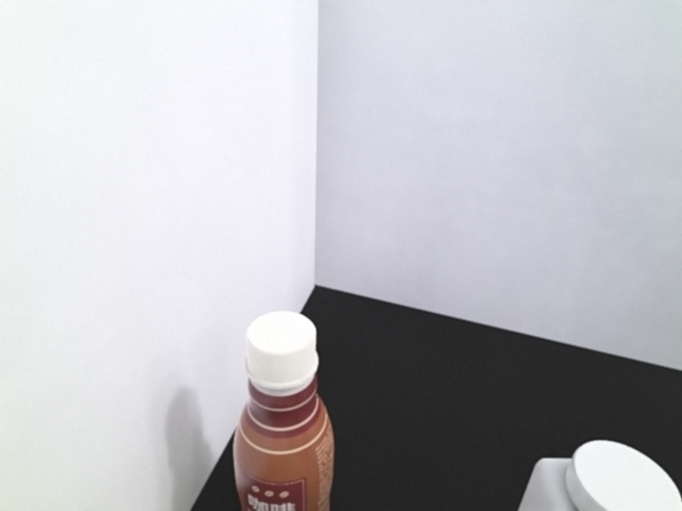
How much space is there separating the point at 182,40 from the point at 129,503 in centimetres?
24.5

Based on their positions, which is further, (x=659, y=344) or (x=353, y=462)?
(x=659, y=344)

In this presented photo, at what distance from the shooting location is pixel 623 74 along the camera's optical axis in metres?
0.369

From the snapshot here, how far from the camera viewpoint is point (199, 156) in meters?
0.259

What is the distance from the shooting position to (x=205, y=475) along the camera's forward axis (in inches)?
13.15

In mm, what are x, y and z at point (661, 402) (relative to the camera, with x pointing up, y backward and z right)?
(-138, -422, 301)

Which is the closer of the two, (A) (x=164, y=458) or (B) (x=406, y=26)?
(A) (x=164, y=458)

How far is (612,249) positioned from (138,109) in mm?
425

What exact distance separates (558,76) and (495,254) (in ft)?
0.584

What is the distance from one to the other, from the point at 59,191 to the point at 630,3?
413 millimetres

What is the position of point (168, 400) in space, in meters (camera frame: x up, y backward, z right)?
(-0.086, -0.266, -0.102)

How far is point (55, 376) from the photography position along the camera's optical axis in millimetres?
178

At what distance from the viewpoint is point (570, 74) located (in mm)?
382

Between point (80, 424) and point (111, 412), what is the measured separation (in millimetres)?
20

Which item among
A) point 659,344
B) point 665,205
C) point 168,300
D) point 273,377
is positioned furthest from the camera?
point 659,344

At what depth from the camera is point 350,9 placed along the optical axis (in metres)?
0.419

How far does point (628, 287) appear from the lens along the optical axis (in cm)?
44.3

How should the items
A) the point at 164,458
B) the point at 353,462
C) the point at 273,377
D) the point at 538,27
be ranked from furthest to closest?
the point at 538,27 > the point at 353,462 > the point at 164,458 > the point at 273,377

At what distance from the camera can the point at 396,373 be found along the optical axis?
1.447 ft

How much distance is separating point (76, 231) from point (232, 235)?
0.142 m

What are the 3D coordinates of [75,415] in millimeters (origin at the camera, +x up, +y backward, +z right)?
(-69, -192, -114)

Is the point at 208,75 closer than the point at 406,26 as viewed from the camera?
Yes

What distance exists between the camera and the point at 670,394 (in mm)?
432
